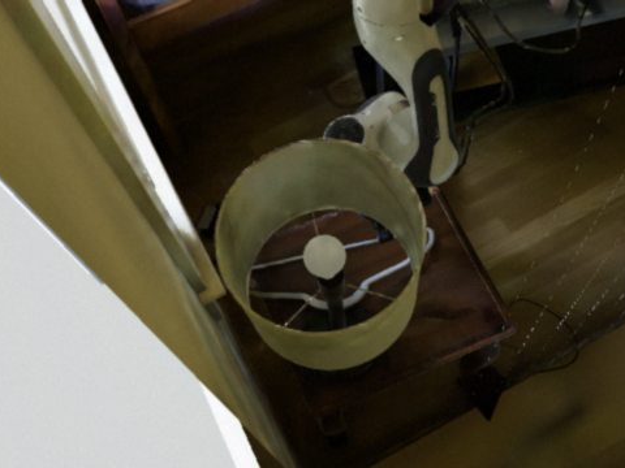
<question>The table lamp at <320, 178> is how far from the camera? Round it. Reply in plain English.</question>
<answer>114 centimeters from the camera.</answer>
<question>which of the surface at <556, 38> and the surface at <302, 234> does the camera see from farther away
Reply in plain English.</question>
<answer>The surface at <556, 38>.</answer>
<question>Camera distance of the surface at <511, 63>? Round it. Reply in plain English.</question>
<answer>Its depth is about 198 centimeters.</answer>
<question>need distance the surface at <347, 27> to the table lamp at <320, 178>
Round it. Reply in plain English.</question>
<answer>approx 136 centimeters</answer>
<question>With the surface at <516, 47> as zero, what's the depth of the surface at <347, 27>? Round it. Reply in plain English.</question>
<answer>Roughly 38 centimeters.</answer>
